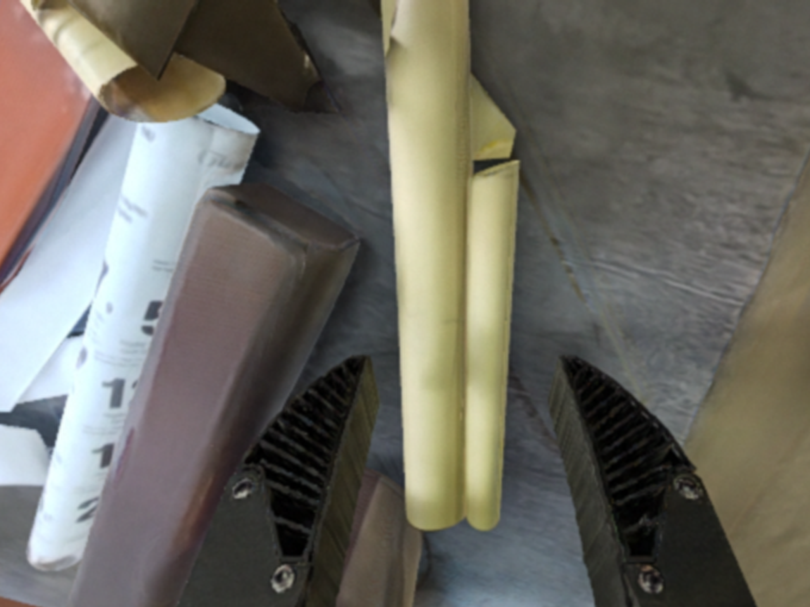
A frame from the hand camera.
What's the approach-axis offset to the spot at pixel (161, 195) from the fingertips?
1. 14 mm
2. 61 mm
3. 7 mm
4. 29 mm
4
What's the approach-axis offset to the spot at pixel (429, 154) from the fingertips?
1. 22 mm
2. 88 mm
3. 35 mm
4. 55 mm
3
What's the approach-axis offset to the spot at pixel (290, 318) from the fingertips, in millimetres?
11 mm
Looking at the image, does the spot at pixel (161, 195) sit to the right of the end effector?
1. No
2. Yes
1
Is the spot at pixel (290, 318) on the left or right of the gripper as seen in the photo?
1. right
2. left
2
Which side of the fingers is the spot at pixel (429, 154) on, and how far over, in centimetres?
left 1.1 cm
